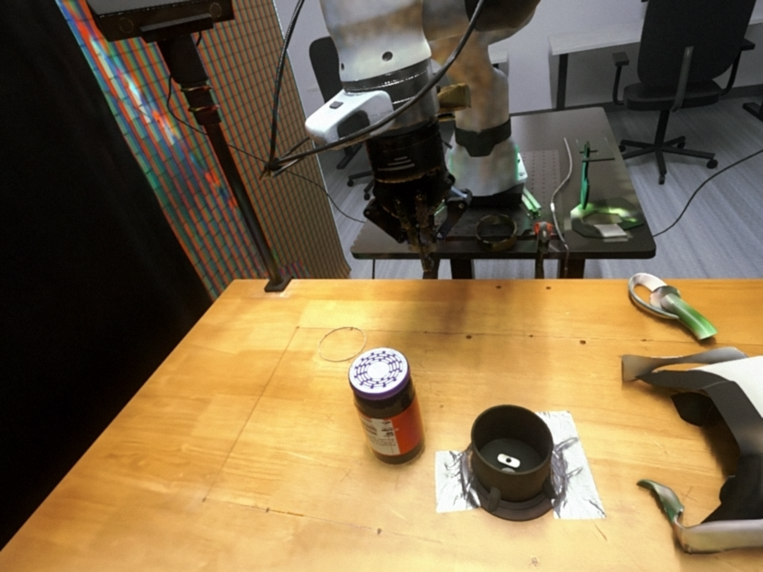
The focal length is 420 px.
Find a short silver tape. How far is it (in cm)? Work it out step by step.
Location: (460, 481)
Edge pixels: (455, 450), (458, 510)
Span in pixels = √((458 − 455)² + (510 − 450)²) = 60 px
Real span ≈ 6.7 cm
Distance = focal length × real span ÷ span in pixels = 420 × 6.7 ÷ 60 = 46.9 cm
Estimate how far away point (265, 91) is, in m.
1.444
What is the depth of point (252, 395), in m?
0.626
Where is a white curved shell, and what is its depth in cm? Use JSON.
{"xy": [742, 403], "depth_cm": 39.8}
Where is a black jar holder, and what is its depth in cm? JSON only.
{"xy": [497, 496], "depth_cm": 42.5}
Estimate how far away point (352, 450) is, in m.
0.519
